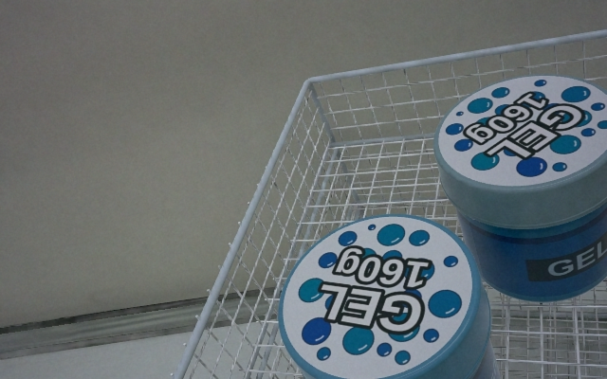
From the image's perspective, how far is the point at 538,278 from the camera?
219 mm

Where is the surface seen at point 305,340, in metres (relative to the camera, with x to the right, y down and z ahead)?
(0.001, 0.047, 0.175)

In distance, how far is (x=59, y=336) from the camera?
664 mm

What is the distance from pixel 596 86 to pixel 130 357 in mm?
516

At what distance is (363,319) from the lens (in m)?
0.173

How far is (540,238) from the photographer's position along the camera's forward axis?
20.3cm

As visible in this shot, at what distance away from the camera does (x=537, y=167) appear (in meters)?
0.191

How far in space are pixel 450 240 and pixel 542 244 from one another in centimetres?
4.6

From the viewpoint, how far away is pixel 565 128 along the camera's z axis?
0.653ft

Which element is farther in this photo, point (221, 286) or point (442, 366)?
point (221, 286)

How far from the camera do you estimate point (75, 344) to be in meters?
0.656

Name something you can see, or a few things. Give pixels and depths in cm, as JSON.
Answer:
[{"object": "white wire desk organizer", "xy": [211, 302], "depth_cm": 23.1}]

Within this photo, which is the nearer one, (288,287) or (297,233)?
(288,287)

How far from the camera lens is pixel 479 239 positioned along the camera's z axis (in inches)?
8.76

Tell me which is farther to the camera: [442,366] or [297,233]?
[297,233]

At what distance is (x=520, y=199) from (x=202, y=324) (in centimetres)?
12.9

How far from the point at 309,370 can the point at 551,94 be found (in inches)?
5.42

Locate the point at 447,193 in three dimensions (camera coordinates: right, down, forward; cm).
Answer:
(5.6, 0.2, 22.1)
